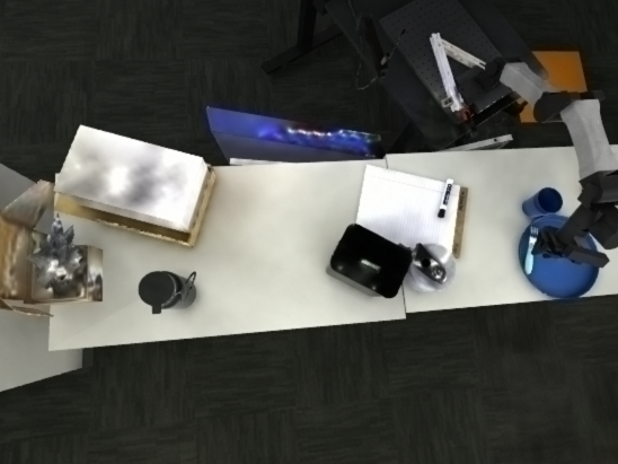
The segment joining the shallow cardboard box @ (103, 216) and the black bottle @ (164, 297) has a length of 385 millimeters.
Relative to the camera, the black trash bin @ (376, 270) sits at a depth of 892 millimeters.
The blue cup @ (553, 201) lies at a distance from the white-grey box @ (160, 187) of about 1069 millimeters.
